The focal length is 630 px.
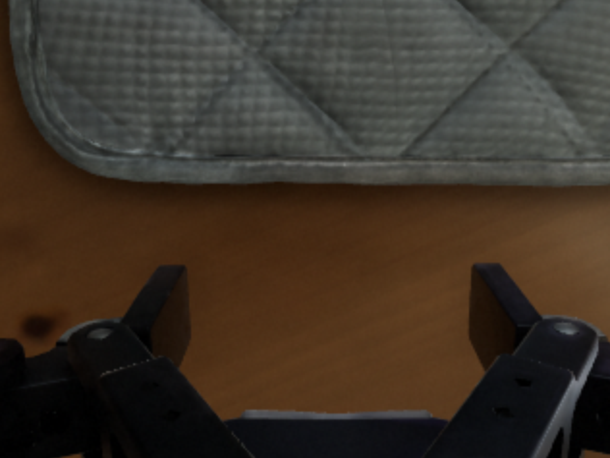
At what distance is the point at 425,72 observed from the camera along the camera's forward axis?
0.611ft

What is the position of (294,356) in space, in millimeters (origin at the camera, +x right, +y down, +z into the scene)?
(-3, 44, 220)

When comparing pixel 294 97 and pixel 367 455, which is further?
pixel 294 97

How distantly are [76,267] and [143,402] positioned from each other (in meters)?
0.138

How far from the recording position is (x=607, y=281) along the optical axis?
210 millimetres

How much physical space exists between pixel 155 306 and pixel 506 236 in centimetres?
12.3

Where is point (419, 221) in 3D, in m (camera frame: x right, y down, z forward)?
(0.038, -0.003, 0.207)

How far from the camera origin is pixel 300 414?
0.098 m

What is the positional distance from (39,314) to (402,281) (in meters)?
0.125

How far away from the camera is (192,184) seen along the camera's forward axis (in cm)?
20.8

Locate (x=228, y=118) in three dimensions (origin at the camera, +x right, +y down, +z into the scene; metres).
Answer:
(-0.023, -0.034, 0.192)

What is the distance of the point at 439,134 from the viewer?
19.1 centimetres

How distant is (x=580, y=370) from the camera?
0.103 m

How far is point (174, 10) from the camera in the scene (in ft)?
0.610

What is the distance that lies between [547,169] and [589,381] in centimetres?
9.5

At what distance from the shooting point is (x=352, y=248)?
21.0cm

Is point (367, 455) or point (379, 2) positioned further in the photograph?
point (379, 2)

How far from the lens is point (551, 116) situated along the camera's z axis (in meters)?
0.188

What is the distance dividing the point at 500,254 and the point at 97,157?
5.28 inches

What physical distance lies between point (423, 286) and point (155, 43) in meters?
0.117
